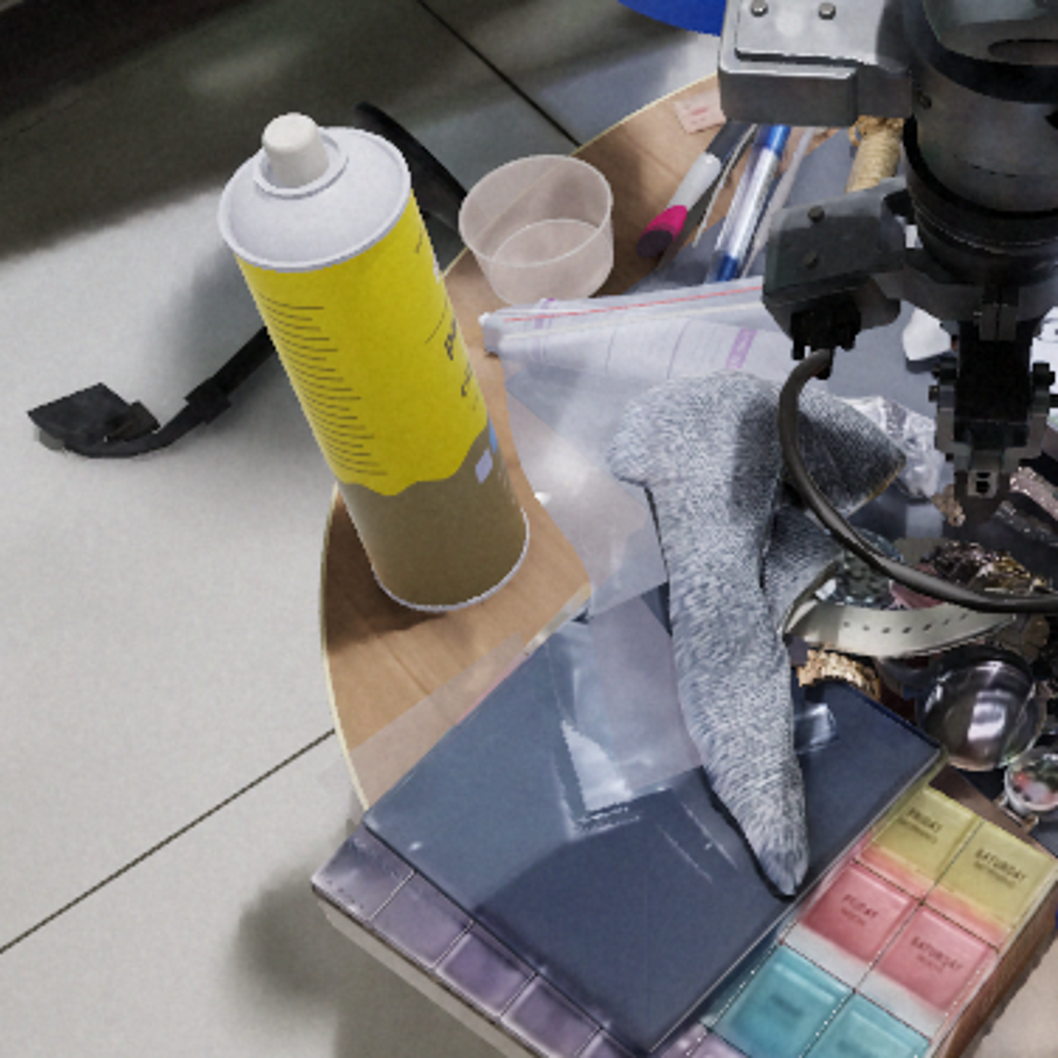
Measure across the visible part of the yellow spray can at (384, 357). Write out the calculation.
Physical size ≈ 6.2 cm
Opposite edges: (298, 396), (458, 324)
Size in pixels = sqrt((458 - 298)^2 + (396 - 324)^2) = 175 px
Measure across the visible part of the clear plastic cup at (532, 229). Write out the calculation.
Physical size ≈ 6.8 cm
Opposite edges: (461, 236), (609, 222)
Size in pixels = sqrt((609 - 461)^2 + (236 - 222)^2) = 149 px
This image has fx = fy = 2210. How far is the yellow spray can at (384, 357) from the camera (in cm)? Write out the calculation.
Depth = focal length * physical size / size in pixels = 2210 * 6.2 / 175 = 78.3 cm
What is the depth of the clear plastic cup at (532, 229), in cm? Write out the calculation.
Depth = focal length * physical size / size in pixels = 2210 * 6.8 / 149 = 100.9 cm
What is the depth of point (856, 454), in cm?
83.4
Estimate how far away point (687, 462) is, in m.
0.795
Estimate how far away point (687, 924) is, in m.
0.740
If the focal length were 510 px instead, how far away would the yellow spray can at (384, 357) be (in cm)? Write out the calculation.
Depth = focal length * physical size / size in pixels = 510 * 6.2 / 175 = 18.1 cm
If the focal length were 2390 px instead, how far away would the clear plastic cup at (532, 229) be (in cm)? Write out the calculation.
Depth = focal length * physical size / size in pixels = 2390 * 6.8 / 149 = 109.1 cm
